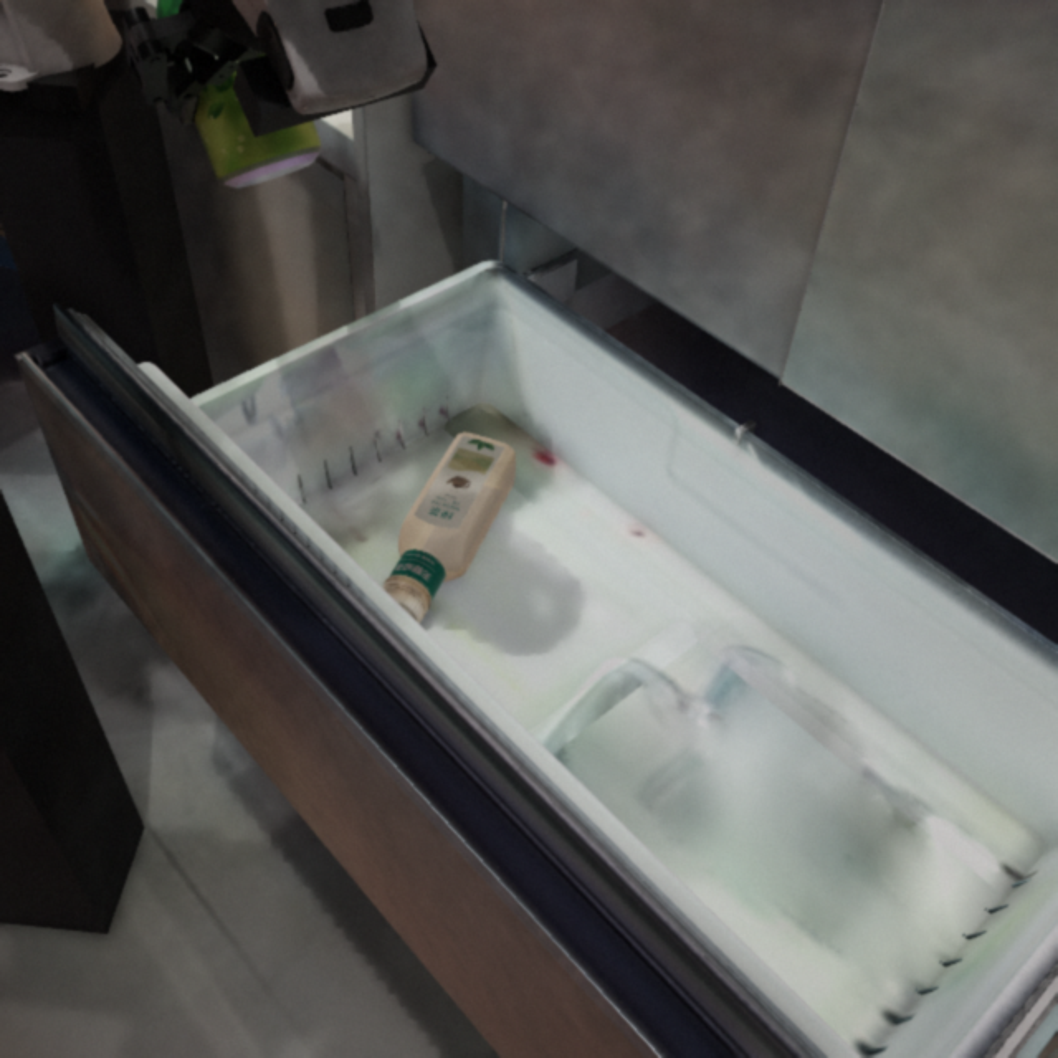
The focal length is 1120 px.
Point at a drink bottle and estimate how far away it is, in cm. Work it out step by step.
Position in the image: (432, 519)
Edges: (416, 500), (484, 537)
Span in pixels = sqrt((484 - 416)^2 + (537 - 500)^2) = 77 px
Real span: about 6.8 cm
Depth = focal length * real span / span in pixels = 1120 * 6.8 / 77 = 98.9 cm
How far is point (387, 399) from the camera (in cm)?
101.9
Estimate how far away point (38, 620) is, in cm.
107.5
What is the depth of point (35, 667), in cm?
107.7
